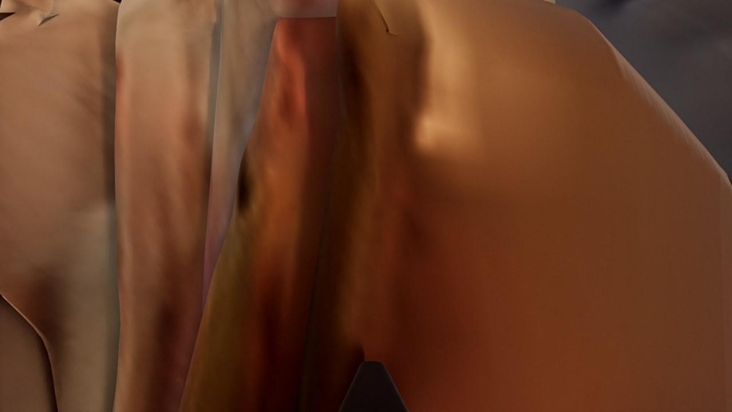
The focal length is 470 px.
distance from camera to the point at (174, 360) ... 5.1 inches
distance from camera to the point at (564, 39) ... 6.0 inches
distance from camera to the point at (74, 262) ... 5.0 inches
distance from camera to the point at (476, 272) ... 4.9 inches
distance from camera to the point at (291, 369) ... 4.6 inches
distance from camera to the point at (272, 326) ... 4.6 inches
